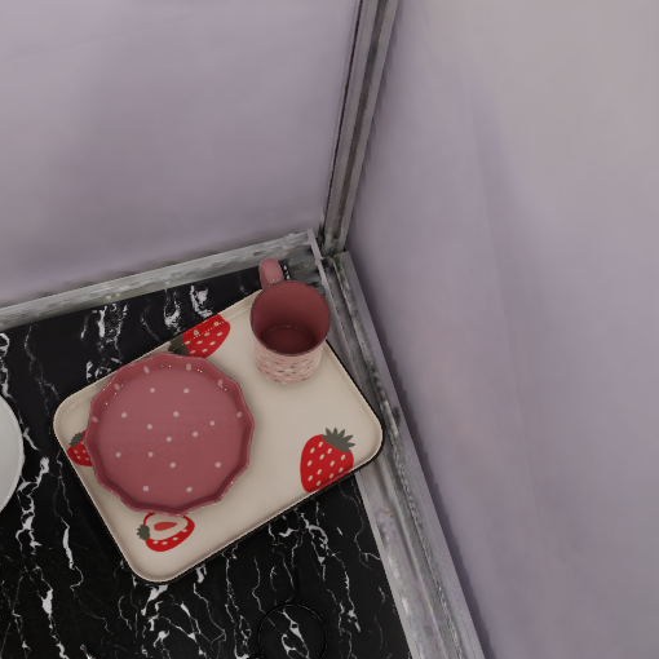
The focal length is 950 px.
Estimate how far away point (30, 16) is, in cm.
78.5
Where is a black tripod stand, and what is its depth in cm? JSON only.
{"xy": [287, 604], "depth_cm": 109.1}
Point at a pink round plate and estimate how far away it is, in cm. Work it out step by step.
Position in the image: (151, 407)
Edges: (87, 421), (250, 446)
Size in pixels = √((250 − 87)² + (446 − 421)²) = 165 px
True size ≈ 19.6 cm
Depth = focal length × true size / size in pixels = 950 × 19.6 / 165 = 112.8 cm
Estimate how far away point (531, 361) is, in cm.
78.3
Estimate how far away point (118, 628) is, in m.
1.089
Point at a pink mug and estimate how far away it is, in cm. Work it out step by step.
Position in the image: (281, 337)
Edges: (249, 315), (329, 330)
Size in pixels = √((329 − 249)² + (330 − 315)²) = 81 px
True size ≈ 9.1 cm
Depth = focal length × true size / size in pixels = 950 × 9.1 / 81 = 106.7 cm
